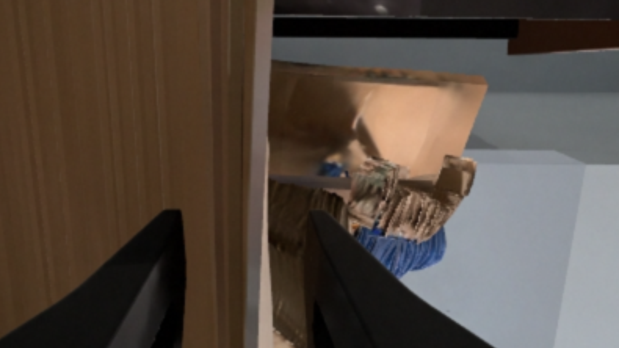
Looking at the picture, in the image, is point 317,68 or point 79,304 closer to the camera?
point 79,304

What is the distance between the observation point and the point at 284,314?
53.5cm

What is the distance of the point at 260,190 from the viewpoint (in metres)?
0.07

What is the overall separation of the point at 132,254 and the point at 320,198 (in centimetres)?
58.2

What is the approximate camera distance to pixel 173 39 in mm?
100

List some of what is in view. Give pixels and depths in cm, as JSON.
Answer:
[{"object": "brown paper bag", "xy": [259, 71], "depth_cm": 6.0}]

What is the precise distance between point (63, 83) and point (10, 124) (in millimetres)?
18

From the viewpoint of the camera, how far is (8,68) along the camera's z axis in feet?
0.39

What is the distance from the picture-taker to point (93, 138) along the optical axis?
0.12 meters

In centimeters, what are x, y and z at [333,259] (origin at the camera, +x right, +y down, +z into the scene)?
(0.3, 1.0, 7.2)

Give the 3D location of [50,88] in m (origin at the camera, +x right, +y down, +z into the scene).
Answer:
(-0.054, -0.018, 0.117)

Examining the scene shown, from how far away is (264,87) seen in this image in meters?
0.06

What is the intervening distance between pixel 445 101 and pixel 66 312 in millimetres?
904

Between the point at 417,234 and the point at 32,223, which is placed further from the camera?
the point at 417,234

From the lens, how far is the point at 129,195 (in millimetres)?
117

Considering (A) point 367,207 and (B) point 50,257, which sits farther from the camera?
(A) point 367,207

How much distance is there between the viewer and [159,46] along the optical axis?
3.94 inches
